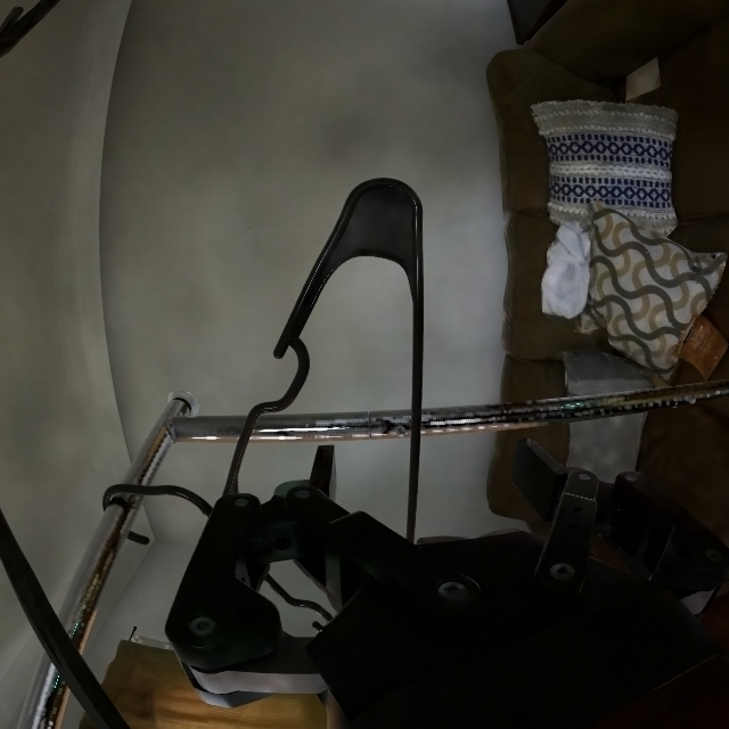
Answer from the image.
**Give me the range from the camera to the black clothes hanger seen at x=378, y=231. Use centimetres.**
18.3 cm.

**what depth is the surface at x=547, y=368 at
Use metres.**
1.291 m.

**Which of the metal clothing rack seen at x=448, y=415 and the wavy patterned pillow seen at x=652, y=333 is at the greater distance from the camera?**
The wavy patterned pillow.

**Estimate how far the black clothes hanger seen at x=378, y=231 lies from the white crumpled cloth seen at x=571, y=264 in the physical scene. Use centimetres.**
106.9 cm.

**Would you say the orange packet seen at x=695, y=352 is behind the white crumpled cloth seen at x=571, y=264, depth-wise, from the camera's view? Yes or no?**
No.

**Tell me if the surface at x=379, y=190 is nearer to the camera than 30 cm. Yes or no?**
Yes.

